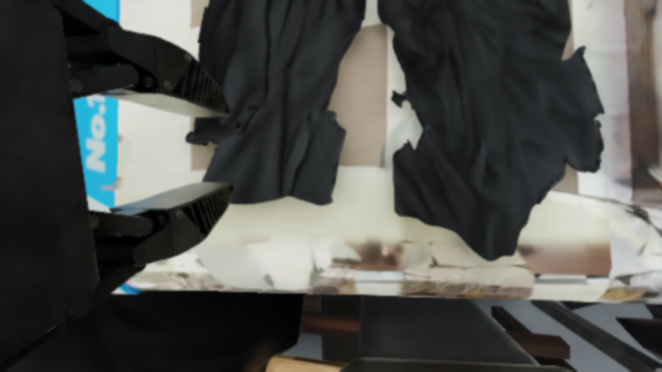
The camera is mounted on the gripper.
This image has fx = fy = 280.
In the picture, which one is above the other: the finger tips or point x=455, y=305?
the finger tips
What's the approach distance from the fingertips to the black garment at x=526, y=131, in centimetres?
about 11.6 centimetres
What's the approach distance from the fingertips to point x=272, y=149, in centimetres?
about 11.6 centimetres
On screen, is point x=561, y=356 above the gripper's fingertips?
no
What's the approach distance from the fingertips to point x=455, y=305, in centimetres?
about 19.8 centimetres
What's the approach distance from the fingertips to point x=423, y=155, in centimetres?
about 11.3 centimetres
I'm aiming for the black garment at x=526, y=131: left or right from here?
right
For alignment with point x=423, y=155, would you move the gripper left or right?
right
